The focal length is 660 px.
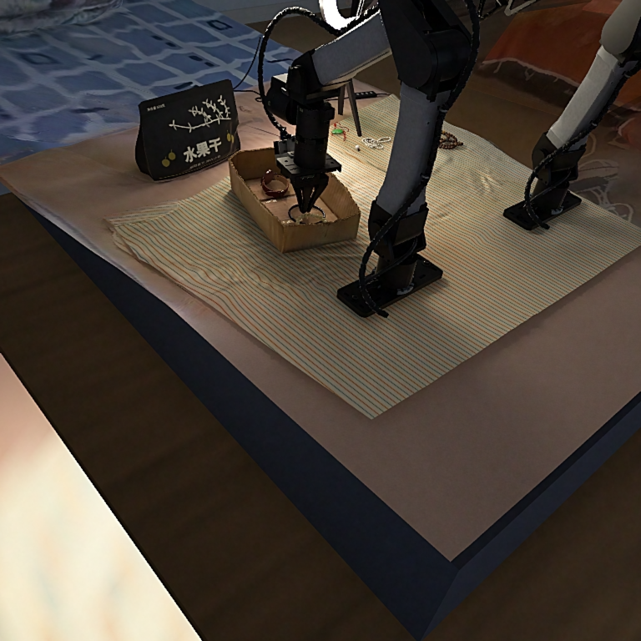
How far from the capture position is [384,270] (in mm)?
1033

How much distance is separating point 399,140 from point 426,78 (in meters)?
0.116

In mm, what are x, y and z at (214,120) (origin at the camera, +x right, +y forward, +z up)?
(-210, 1308, 398)

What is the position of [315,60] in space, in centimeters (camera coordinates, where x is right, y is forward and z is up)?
(-0.7, 100.8, 39.9)

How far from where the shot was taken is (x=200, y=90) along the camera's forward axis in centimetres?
127.9

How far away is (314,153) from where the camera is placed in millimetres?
1118

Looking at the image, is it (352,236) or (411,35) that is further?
(352,236)

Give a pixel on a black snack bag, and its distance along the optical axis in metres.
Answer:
(179,129), 1.253 metres

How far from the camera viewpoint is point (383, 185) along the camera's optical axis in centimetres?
99.6

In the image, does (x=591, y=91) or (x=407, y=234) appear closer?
(x=407, y=234)

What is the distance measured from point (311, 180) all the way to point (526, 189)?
421 millimetres

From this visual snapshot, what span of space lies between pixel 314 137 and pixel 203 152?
0.298 metres

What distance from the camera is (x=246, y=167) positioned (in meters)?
1.283

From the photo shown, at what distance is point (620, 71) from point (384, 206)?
0.498 metres

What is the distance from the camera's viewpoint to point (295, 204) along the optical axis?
125.7 cm

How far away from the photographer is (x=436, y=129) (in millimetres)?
910

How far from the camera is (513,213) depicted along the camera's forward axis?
1.320m

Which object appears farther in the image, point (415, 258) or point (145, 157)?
point (145, 157)
